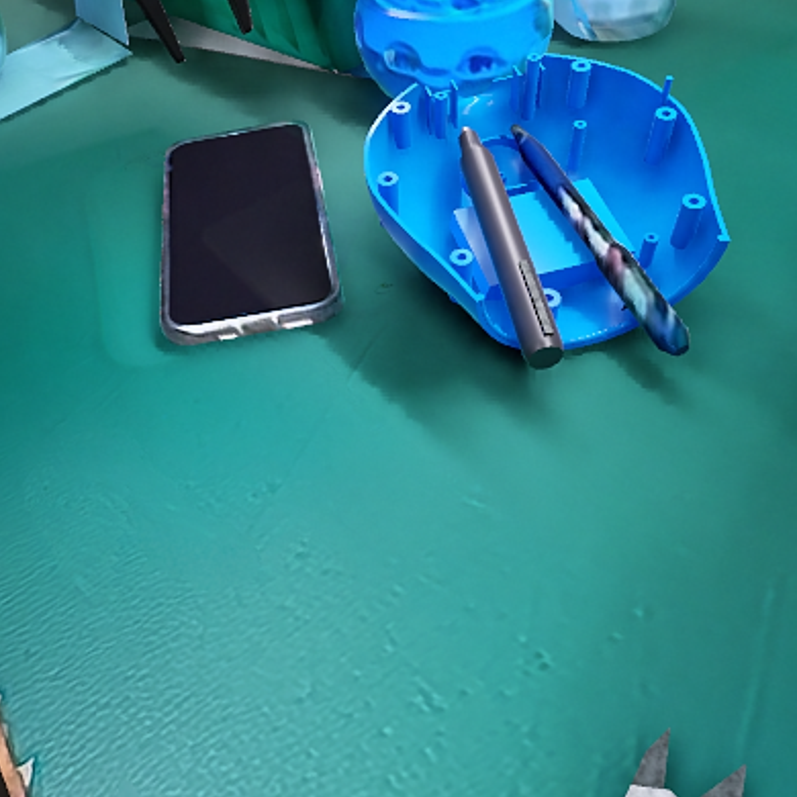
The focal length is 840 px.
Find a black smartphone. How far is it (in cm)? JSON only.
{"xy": [225, 262], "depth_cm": 38.9}
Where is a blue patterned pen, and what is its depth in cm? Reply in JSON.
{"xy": [601, 244], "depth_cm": 33.2}
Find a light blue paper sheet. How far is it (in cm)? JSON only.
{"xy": [27, 76], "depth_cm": 59.0}
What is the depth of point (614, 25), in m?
0.497
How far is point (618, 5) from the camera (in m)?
0.488
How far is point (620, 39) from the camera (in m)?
0.510
